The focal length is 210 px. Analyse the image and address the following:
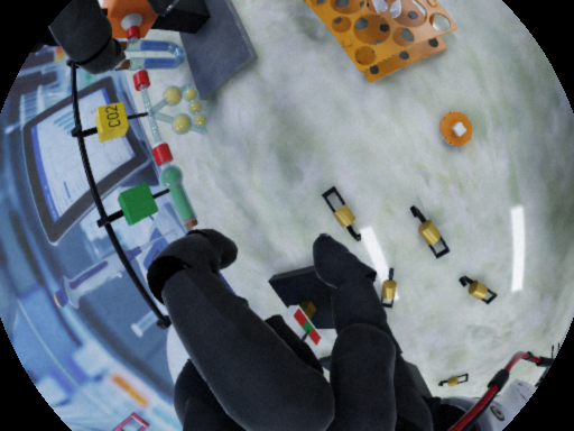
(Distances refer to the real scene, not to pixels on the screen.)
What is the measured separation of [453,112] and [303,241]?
10.21 inches

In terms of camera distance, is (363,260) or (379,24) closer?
(379,24)

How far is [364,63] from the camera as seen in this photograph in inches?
6.45

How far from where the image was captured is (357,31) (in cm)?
14.9

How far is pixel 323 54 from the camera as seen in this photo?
18.5cm

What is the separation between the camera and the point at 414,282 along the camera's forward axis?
0.241m

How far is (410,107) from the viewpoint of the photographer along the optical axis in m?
0.167

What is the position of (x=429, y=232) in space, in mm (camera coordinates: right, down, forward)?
(154, 19, 189)

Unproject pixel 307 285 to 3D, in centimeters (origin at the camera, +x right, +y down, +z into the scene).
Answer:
(3.3, 11.0, 31.6)

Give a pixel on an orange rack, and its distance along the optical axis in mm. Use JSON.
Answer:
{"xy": [362, 54], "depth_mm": 160}

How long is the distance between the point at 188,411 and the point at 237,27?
0.351 metres

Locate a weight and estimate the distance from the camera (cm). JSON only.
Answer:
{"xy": [390, 290], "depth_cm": 24.3}

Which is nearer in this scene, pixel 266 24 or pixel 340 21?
pixel 340 21

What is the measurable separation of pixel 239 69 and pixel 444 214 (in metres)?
0.317

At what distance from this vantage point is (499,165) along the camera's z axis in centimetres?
13.4

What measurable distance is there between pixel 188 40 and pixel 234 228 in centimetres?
35.8

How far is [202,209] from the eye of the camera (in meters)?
0.420

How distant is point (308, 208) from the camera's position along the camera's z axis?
0.283 meters

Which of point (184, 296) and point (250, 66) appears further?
point (250, 66)
